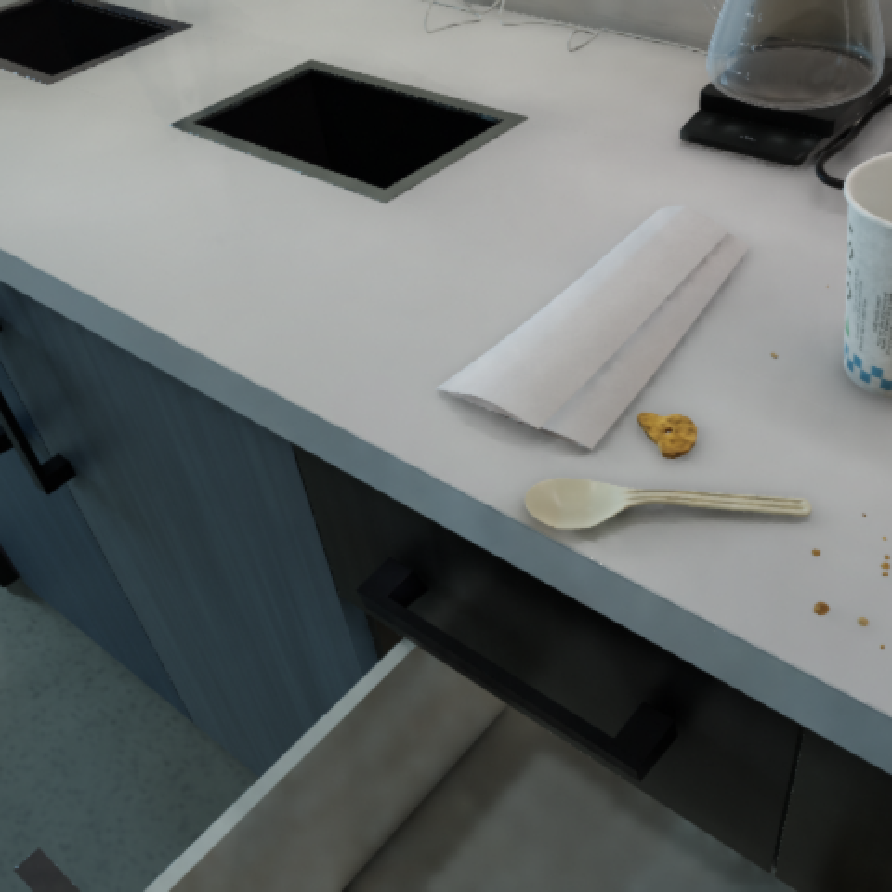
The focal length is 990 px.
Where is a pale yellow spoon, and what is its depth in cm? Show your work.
Position in the image: (562, 498)
Opposite edges: (525, 503), (810, 503)
Size in pixels = 810 − 525 = 285 px
Physical size ≈ 14.4 cm
Distance = focal length × physical size ÷ size in pixels = 990 × 14.4 ÷ 285 = 50.0 cm
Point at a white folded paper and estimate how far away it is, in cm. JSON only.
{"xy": [682, 255], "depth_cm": 65.6}
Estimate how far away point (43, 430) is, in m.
1.030
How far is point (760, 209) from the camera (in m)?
0.729
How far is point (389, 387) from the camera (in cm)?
60.3
